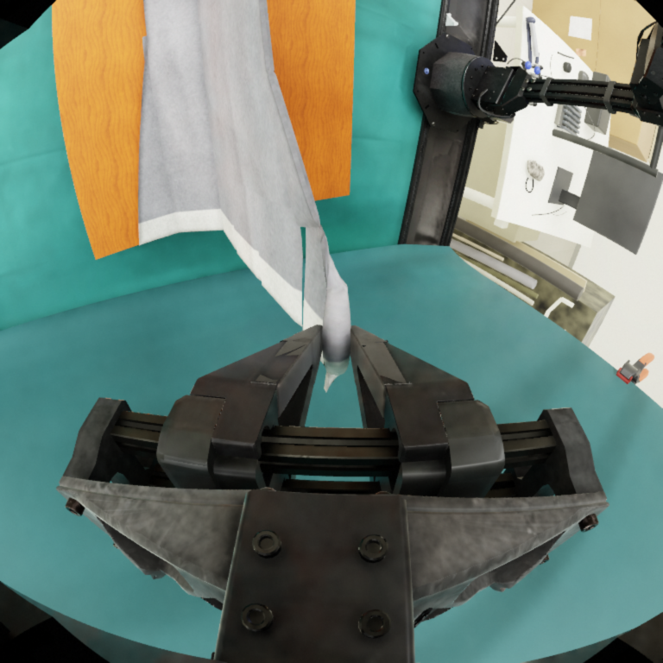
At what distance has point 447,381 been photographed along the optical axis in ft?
0.30

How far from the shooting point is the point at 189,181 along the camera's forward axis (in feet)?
1.10

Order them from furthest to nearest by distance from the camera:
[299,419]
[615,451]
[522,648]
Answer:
[615,451], [522,648], [299,419]

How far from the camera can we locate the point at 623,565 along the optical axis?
8.06 inches

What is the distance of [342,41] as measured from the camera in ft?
1.09

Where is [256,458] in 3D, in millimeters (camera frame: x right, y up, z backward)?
(-18, -31, -77)

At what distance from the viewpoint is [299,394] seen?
13.3cm

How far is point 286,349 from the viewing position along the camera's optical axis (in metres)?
0.12

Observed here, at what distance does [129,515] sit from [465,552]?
6.8 cm

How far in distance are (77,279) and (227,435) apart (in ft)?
1.62

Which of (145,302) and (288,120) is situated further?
(145,302)

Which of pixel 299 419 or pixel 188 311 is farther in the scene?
pixel 188 311

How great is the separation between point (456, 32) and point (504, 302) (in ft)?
1.93

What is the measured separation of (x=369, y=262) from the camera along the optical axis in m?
0.66

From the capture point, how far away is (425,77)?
0.48 meters

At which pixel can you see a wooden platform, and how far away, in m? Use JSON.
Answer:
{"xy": [85, 82], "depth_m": 0.217}

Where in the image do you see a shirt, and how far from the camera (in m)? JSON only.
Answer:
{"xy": [213, 76], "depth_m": 0.224}

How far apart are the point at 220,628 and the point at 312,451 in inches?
2.02

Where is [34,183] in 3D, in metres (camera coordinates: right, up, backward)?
(-0.391, 0.194, -0.295)
